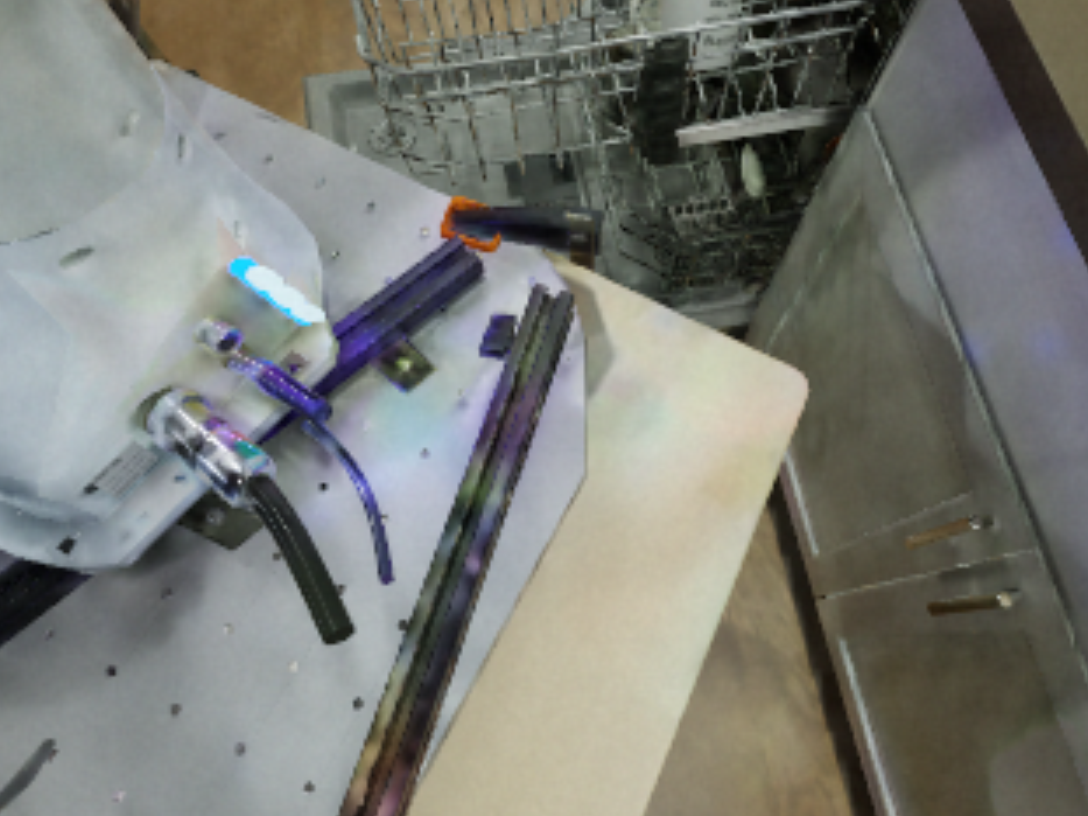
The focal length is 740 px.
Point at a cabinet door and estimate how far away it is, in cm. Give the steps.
Pixel: (883, 362)
Edge pixels: (817, 189), (927, 573)
Size in pixels = √((927 - 817)² + (573 - 189)²) = 399 px
Actual size ≈ 41.9 cm
Distance = focal length × actual size / size in pixels = 740 × 41.9 / 399 = 77.7 cm
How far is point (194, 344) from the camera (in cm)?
34.2
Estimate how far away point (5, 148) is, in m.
0.237
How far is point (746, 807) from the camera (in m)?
1.097
